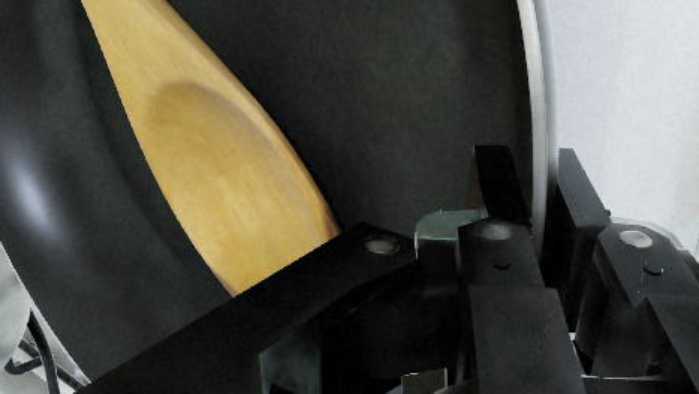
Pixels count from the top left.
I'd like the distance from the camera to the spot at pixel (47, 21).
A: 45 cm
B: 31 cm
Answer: B: 31 cm
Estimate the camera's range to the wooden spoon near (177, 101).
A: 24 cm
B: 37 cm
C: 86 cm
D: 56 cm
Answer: A: 24 cm
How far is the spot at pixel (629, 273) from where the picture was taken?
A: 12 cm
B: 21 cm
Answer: A: 12 cm
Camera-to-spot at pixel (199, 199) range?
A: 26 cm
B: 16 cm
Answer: A: 26 cm
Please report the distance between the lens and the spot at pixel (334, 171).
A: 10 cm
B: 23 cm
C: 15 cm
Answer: B: 23 cm
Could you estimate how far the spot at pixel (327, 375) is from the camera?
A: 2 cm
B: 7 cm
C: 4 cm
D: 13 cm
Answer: D: 13 cm
